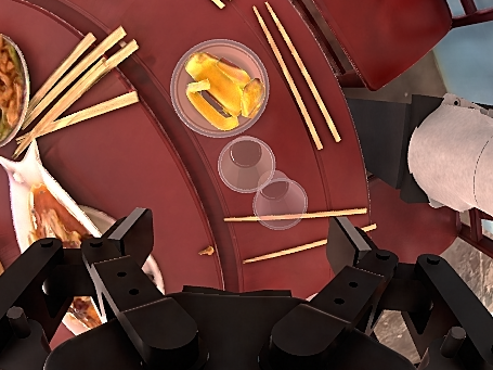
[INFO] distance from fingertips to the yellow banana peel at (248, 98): 24 centimeters
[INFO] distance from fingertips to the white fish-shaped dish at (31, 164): 39 centimeters
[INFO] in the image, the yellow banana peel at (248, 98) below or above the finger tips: above
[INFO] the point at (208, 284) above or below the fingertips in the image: below
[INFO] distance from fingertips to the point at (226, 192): 31 centimeters
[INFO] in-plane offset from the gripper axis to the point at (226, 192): left 3 centimeters, down 8 centimeters
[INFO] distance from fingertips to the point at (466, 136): 34 centimeters
